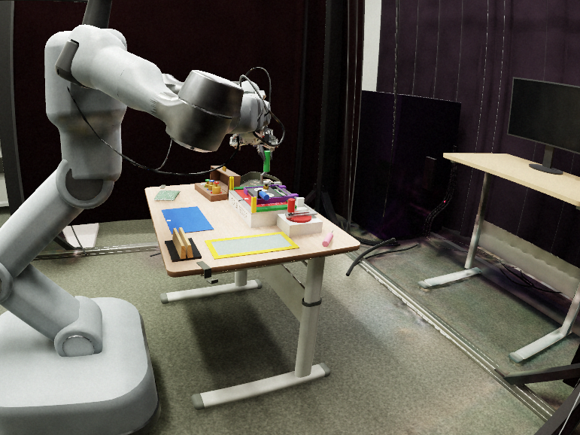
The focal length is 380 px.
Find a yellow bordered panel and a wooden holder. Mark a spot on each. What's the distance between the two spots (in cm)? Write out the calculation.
Yellow bordered panel: at (235, 250), depth: about 108.9 cm
Wooden holder: at (188, 247), depth: about 101.1 cm
Gap across the image: about 12.3 cm
Depth gap = 108.9 - 101.1 = 7.8 cm
Straight-line distance = sqrt(gap across the image^2 + depth gap^2) = sqrt(12.3^2 + 7.8^2) = 14.6 cm
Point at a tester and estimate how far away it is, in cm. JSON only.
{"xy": [286, 217], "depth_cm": 122.6}
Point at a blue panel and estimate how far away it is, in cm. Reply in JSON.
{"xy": [197, 220], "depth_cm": 129.6}
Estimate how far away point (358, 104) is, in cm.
230.6
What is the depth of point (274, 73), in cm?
236.1
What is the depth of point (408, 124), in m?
2.319
